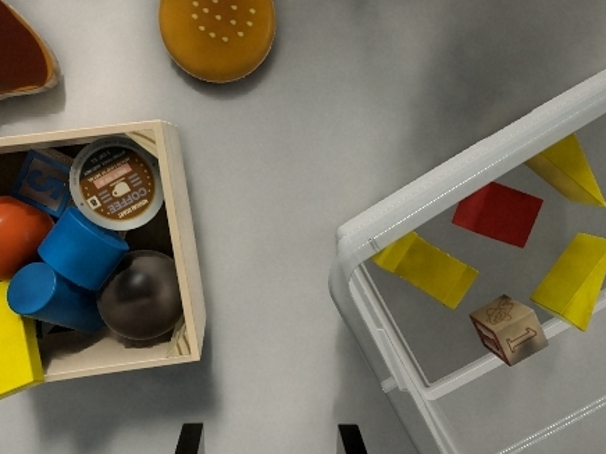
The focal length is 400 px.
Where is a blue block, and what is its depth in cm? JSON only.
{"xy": [84, 247], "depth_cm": 21.2}
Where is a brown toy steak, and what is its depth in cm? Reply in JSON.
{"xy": [10, 64], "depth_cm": 23.4}
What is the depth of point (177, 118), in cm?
25.9
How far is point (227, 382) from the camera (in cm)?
29.4
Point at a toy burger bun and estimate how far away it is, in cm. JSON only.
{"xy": [206, 3], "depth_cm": 23.3}
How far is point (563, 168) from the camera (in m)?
0.252
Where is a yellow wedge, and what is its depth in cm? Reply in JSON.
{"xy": [577, 295], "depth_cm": 26.7}
